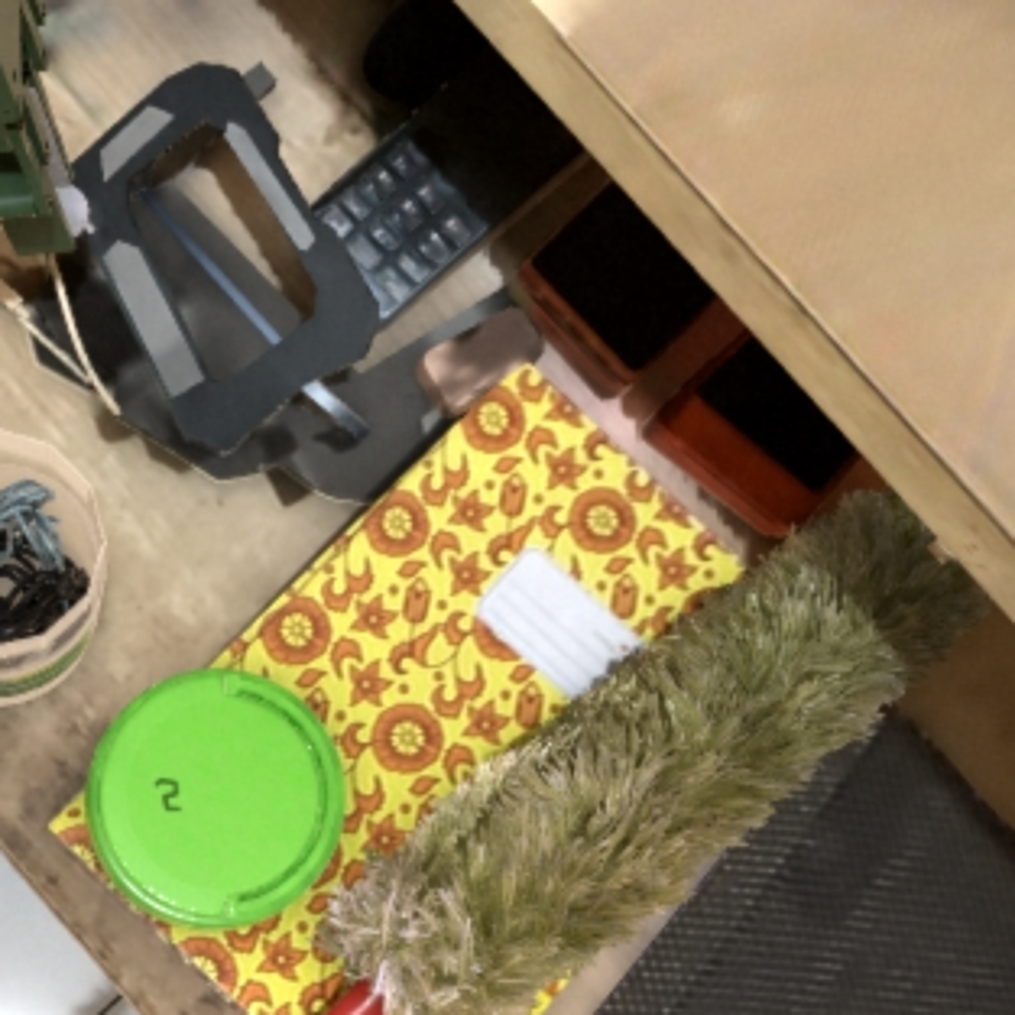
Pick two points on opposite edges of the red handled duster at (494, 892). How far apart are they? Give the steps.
True span ≈ 9.2 cm
Edge pixels: (428, 814), (567, 978)
Span in pixels = √((567 − 428)² + (978 − 814)²) = 215 px
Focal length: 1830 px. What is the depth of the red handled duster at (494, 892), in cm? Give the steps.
Depth = focal length × true span ÷ span in pixels = 1830 × 9.2 ÷ 215 = 78.3 cm
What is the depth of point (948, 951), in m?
0.886
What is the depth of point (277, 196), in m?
0.797
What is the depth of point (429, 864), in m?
0.790
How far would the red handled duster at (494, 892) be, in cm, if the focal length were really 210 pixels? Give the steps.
Depth = focal length × true span ÷ span in pixels = 210 × 9.2 ÷ 215 = 9.0 cm
